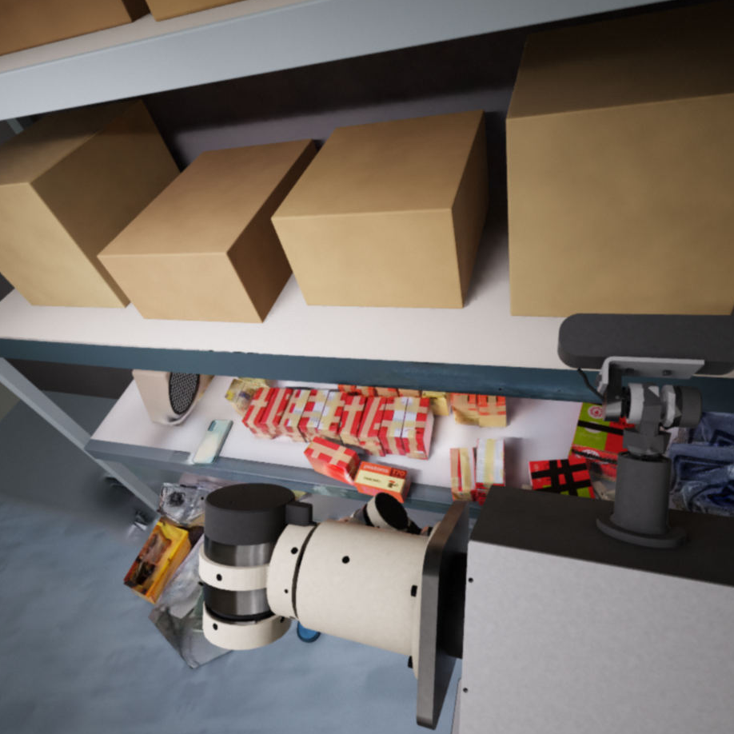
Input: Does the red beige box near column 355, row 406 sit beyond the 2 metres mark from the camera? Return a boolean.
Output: false
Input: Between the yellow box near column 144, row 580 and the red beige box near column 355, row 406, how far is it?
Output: 1.22 metres
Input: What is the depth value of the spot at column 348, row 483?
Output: 1.24 metres
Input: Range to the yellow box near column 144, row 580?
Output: 1.85 metres
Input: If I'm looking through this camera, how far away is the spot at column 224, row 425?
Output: 1.47 metres
